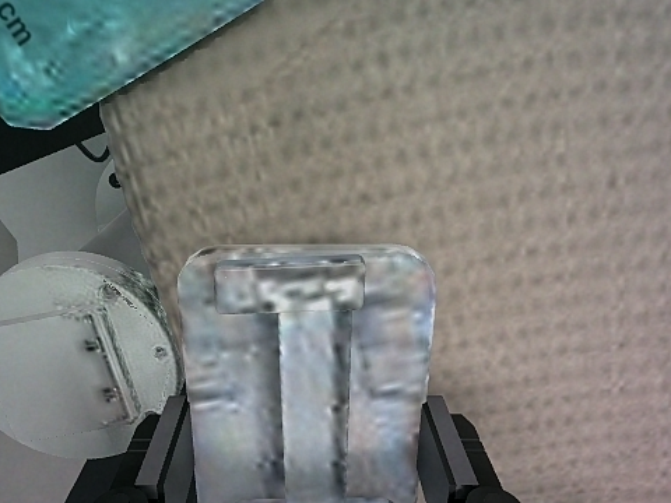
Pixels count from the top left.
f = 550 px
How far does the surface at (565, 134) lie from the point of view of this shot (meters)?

0.199

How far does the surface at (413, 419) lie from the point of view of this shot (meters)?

0.155

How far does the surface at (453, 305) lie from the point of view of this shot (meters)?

0.219

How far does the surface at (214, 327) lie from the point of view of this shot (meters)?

0.141

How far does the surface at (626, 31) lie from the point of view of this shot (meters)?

0.188

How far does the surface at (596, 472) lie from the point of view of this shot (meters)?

0.252

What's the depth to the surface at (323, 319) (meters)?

0.137

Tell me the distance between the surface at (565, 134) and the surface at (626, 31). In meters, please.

0.037

